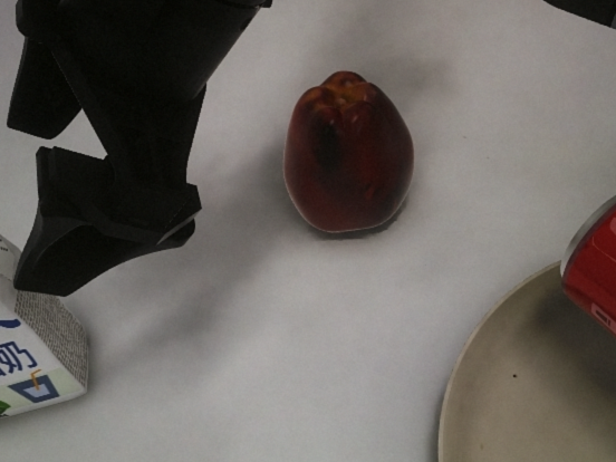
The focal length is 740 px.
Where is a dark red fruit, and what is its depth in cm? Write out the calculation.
Pixel: (325, 154)
Endpoints: (349, 71), (349, 230)
Size in the image = 230 - 71 = 159 px
True size ≈ 8.7 cm
Depth = focal length × true size / size in the image = 740 × 8.7 / 159 = 40.5 cm
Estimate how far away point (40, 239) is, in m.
0.250
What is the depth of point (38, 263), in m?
0.271
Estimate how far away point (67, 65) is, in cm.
24.3
